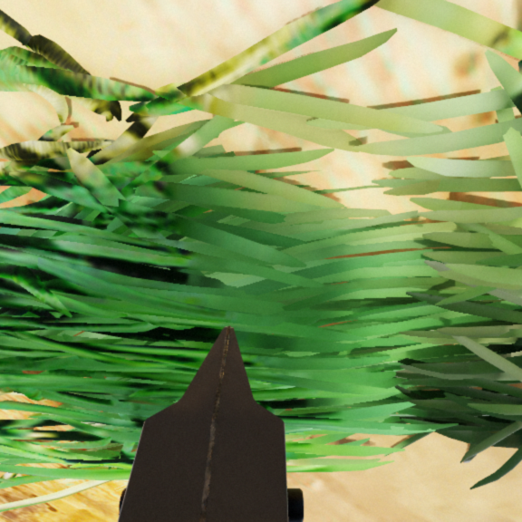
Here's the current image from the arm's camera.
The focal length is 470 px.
Suppose you drive the end effector forward by 0.02 meters. Would you still come up short of the spot at (307, 380)? (Y/N)
Y
Does the spot at (307, 380) appear on the left or right relative to the tool tip?
right
